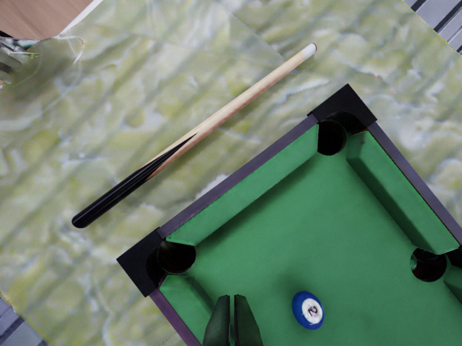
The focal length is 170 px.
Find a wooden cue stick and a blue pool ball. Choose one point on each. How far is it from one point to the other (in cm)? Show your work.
Wooden cue stick: at (269, 80), depth ≈ 19.5 cm
Blue pool ball: at (309, 307), depth ≈ 12.9 cm
Offset across the image ≈ 21.4 cm
Depth offset = 19.5 - 12.9 = 6.6 cm
Straight-line distance = sqrt(offset across the image^2 + depth offset^2) = sqrt(21.4^2 + 6.6^2) = 22.4 cm
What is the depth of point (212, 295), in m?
0.150
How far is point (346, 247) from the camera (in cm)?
15.2
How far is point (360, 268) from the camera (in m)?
0.152
